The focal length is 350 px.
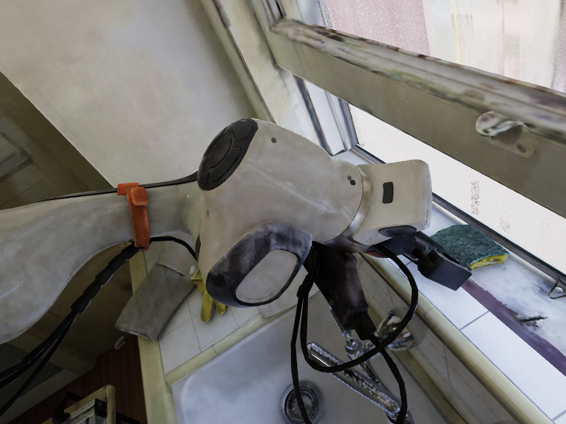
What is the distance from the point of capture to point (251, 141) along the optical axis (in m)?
0.264

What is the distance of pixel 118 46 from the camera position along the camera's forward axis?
0.563 m

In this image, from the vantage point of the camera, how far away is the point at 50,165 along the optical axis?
1481 mm

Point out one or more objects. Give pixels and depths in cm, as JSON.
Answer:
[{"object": "window sash", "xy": [478, 112], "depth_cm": 25.0}, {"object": "grey cloth", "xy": [147, 312], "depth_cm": 94.6}]

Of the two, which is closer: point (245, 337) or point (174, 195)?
point (174, 195)

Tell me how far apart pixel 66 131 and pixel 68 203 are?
35.4cm

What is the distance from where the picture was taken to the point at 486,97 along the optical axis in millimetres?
248

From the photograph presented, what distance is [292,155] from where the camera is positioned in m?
0.276

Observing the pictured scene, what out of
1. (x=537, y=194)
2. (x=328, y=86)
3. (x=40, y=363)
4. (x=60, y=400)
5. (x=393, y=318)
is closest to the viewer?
(x=537, y=194)

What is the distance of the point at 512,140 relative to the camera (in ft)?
0.780

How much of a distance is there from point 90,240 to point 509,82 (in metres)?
0.379

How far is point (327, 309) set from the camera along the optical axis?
0.892 meters

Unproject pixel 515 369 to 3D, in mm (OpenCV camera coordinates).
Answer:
(240, 163, 365)

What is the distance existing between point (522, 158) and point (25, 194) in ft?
6.013

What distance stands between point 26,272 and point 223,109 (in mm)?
509

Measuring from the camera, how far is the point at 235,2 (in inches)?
20.53

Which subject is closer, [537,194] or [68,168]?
[537,194]

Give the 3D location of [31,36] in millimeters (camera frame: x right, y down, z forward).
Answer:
(-381, -266, 509)
